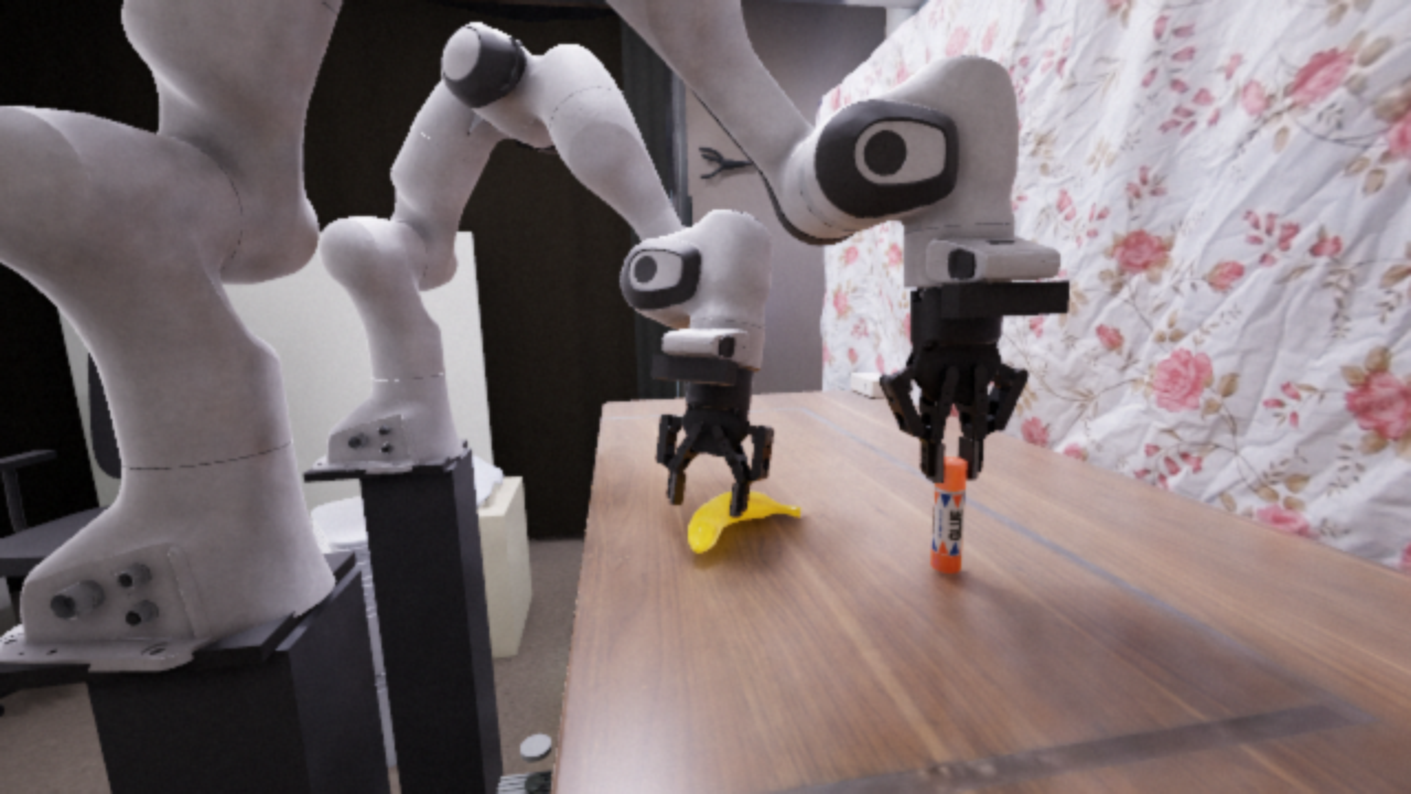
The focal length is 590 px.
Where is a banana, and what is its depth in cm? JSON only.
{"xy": [711, 517], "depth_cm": 63.1}
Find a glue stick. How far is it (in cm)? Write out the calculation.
Location: (946, 503)
Edge pixels: (945, 572), (949, 491)
Apparent span = sqrt((949 - 945)^2 + (572 - 491)^2) = 81 px
True span ≈ 7.8 cm
Depth = focal length * true span / apparent span = 590 * 7.8 / 81 = 56.8 cm
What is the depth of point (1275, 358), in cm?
63.7
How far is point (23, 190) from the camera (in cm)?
34.0
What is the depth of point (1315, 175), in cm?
58.4
